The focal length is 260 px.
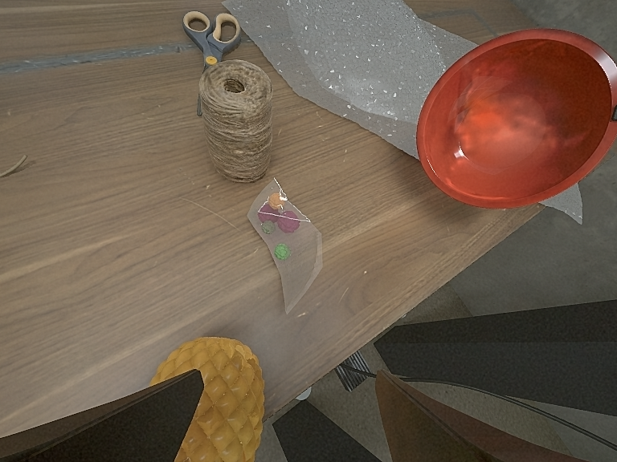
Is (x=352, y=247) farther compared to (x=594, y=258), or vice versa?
(x=594, y=258)

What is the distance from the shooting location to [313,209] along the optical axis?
331mm

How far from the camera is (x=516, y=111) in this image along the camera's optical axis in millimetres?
288

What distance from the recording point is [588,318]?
48.7 cm

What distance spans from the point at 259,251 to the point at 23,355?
0.20 meters

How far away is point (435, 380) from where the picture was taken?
18.87 inches

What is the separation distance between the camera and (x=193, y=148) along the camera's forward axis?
12.77 inches

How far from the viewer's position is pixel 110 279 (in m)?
0.25

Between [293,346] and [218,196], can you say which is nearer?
[293,346]

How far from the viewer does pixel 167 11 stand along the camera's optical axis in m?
0.40

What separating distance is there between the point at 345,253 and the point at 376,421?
1046 mm

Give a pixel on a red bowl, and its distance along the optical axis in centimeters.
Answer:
(524, 99), 28.3 centimeters

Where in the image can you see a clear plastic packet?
(279, 224)

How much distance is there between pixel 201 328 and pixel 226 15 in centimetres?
45.4

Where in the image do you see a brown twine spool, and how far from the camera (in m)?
[234, 98], 0.228 m

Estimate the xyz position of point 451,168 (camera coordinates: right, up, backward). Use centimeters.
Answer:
(17.6, 7.6, -32.0)

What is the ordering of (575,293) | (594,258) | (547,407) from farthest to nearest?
(547,407), (575,293), (594,258)

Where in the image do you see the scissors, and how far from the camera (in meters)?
(205, 43), 0.381 meters

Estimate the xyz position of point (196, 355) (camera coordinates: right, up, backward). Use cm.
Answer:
(-7.6, -8.5, -18.2)

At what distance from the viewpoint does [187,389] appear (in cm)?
10.1

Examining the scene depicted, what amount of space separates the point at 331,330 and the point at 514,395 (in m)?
0.64
